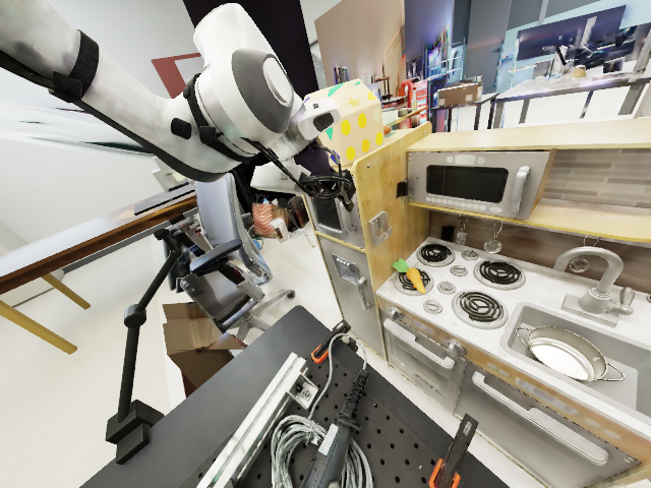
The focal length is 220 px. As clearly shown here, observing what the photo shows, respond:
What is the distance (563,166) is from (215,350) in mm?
1179

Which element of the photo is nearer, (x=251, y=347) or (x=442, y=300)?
(x=251, y=347)

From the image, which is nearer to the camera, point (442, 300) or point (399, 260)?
point (442, 300)

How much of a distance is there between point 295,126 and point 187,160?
0.520ft

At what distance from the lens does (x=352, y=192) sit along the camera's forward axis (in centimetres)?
42.8

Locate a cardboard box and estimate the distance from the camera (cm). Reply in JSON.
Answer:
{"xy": [191, 336], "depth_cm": 85.5}

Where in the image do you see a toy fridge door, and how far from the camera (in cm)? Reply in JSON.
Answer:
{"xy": [349, 285], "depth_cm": 91.4}

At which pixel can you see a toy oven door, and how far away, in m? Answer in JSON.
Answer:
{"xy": [403, 344], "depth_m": 0.869}

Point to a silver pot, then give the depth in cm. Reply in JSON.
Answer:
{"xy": [567, 354], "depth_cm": 55.0}

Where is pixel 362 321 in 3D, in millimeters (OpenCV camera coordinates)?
(176, 368, 1026)

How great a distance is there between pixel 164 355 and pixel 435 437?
179.8cm

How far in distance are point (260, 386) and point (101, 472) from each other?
31.8 cm

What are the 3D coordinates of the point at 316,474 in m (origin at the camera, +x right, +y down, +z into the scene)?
(-0.012, 0.313, 0.294)

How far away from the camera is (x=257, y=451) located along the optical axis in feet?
1.185

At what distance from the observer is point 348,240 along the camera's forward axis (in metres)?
0.726

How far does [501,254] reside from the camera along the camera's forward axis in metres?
0.769

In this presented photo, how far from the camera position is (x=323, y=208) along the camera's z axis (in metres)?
0.729

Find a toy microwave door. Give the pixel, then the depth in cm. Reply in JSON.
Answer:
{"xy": [430, 180], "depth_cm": 65.7}

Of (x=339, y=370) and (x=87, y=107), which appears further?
(x=339, y=370)

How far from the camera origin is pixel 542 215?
20.93 inches

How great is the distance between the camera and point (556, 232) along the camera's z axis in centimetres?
60.4

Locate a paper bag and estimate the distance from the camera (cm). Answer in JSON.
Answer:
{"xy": [261, 211], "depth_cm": 234.7}

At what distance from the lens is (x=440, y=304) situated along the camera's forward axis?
670 millimetres
